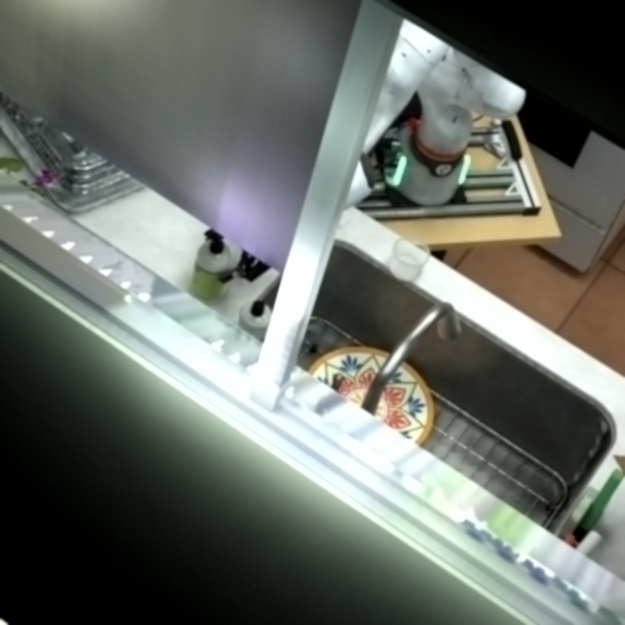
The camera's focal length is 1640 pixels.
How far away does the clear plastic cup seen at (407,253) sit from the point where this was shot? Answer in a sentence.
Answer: From the viewpoint of this photo, the clear plastic cup seen at (407,253) is 3.28 m away.
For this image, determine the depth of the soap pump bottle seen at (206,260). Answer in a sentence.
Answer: Seen from the camera, the soap pump bottle seen at (206,260) lies at a depth of 3.03 m.
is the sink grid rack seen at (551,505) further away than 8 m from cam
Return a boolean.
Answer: False
